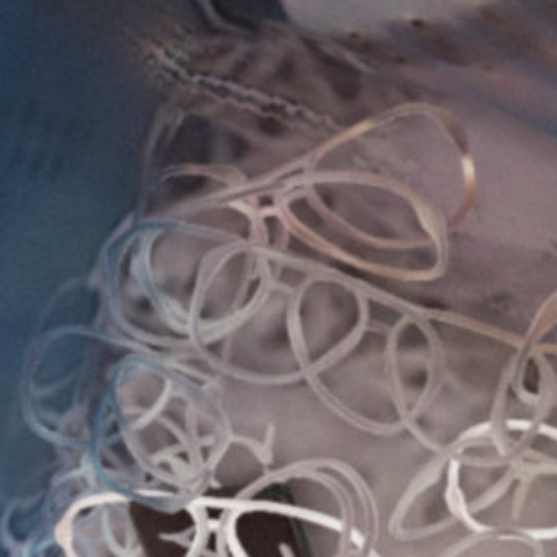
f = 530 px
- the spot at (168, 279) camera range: 25.0 cm
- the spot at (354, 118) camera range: 23.7 cm
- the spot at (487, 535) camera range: 17.3 cm
